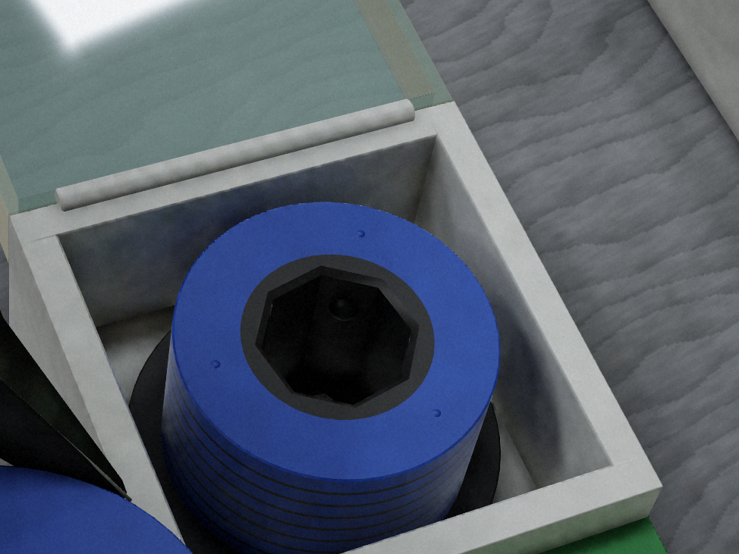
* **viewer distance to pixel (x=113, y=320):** 0.367 meters
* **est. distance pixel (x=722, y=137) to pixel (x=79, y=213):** 0.130 meters
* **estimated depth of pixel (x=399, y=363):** 0.342 meters
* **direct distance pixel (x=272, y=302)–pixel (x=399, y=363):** 0.023 meters
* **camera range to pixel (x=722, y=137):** 0.411 meters
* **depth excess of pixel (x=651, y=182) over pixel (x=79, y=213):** 0.060 meters
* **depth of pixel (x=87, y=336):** 0.331 meters
